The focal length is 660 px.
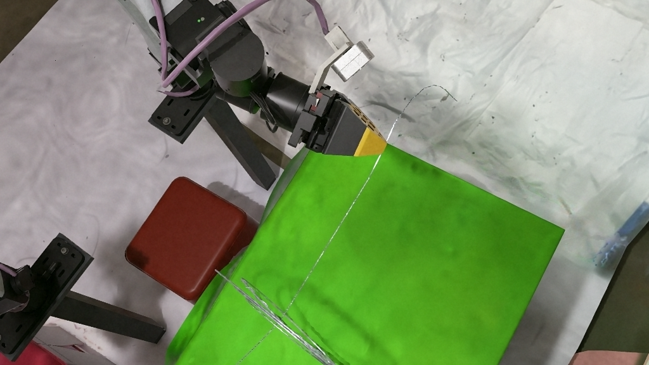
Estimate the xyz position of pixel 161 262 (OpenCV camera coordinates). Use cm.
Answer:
(-34.2, 16.9, 139.1)

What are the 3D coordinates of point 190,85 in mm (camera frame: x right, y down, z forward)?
(-233, -168, 1148)

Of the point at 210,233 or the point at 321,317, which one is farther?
the point at 210,233

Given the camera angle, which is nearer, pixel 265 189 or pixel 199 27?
pixel 199 27

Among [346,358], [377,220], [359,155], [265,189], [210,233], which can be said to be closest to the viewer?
[359,155]

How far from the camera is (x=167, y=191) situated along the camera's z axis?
1.448 m

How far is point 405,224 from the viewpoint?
1.084m

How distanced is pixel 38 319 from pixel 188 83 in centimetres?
46.9

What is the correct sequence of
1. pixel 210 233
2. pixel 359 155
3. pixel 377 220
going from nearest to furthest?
pixel 359 155
pixel 377 220
pixel 210 233

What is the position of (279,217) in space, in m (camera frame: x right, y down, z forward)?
(-0.076, 0.059, 1.124)

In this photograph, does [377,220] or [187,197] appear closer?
[377,220]

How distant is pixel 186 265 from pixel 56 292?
1.033 ft

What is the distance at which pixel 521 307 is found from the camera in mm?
1011

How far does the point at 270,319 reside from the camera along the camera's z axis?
1.067 m

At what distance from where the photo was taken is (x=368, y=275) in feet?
3.496

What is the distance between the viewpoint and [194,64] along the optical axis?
74.6cm

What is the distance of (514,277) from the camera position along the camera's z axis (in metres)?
1.027

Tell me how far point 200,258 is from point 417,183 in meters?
0.522

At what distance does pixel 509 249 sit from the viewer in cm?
104.4

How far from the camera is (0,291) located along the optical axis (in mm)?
963

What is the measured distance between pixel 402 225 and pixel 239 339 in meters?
0.322

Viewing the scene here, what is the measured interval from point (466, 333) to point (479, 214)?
0.629 feet

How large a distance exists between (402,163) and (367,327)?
28.1cm
